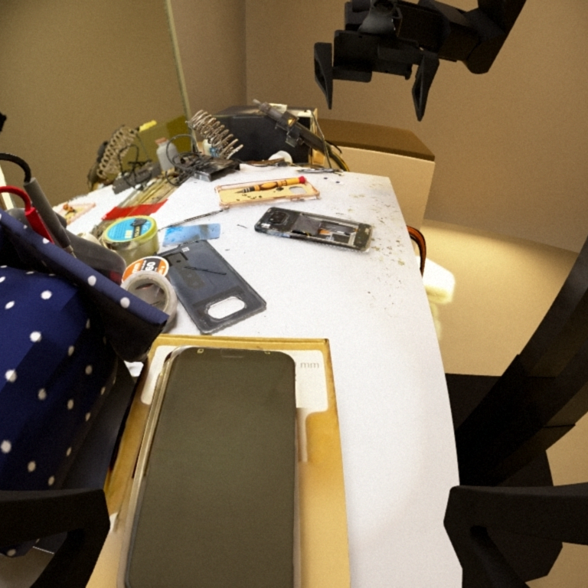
[INFO] fingertips to the blue film sheet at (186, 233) along approach axis (mm): 378
[INFO] forward distance from fingertips along the gripper's pointing direction to pixel (284, 310) (mm): 267
[INFO] side offset from the jaws to the disassembled phone at (331, 233) (mm; use signs: + is right): +84
[INFO] lateral correction for the blue film sheet: left
[INFO] tool-frame planar fingertip move to the gray phone back cover at (194, 300) (mm; use signs: + is right and down): (-86, -75)
